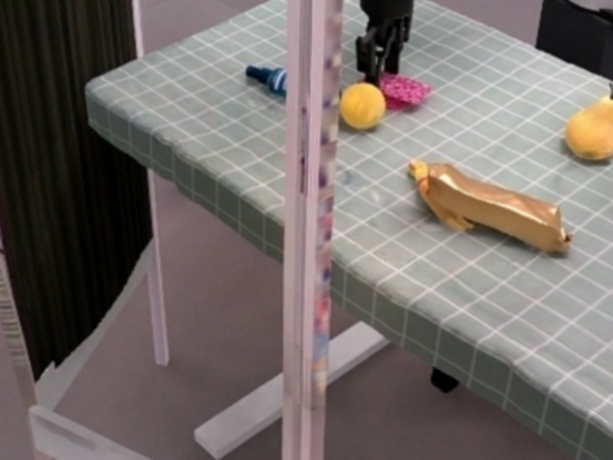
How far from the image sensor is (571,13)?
1.85 metres

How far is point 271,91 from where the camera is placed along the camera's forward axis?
5.224 ft

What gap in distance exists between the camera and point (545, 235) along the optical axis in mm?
1308

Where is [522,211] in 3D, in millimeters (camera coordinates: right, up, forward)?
(256, 22, 1307)

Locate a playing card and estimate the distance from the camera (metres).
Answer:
[388,80], 1.602 metres

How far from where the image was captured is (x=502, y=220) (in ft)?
4.34

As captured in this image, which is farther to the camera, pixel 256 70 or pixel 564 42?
pixel 564 42

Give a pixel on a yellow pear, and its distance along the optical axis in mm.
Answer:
[587, 142], 1462 mm

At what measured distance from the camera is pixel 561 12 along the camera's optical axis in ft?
6.11

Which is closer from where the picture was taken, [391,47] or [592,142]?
[592,142]

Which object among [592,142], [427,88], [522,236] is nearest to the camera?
[522,236]

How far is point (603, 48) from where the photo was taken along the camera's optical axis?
1821 millimetres

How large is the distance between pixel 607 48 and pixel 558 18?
0.338 feet

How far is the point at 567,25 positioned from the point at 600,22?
0.07 meters

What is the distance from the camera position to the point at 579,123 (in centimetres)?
147.0

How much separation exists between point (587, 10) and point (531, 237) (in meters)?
0.66

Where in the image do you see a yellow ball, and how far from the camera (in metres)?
[356,112], 1.500 metres

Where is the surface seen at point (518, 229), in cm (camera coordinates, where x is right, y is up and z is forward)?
(25.4, 0.1, 132.2)

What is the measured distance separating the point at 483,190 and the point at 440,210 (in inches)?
2.51

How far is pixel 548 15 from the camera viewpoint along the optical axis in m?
1.89

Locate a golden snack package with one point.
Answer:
(456, 188)
